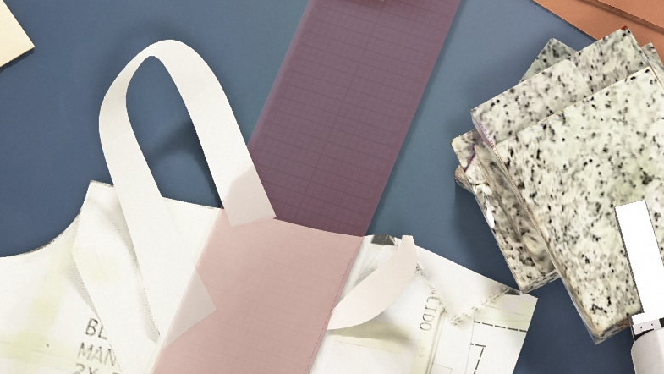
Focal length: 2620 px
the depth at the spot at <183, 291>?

The camera is 5.7 ft from the spot at <183, 291>.

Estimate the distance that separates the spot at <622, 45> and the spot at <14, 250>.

That's roughly 1.4 ft.

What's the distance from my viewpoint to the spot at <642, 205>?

I'd say 5.1 ft.

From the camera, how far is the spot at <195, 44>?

It's about 6.0 ft away.

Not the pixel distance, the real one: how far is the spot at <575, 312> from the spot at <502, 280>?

Best guess: 0.2 ft.

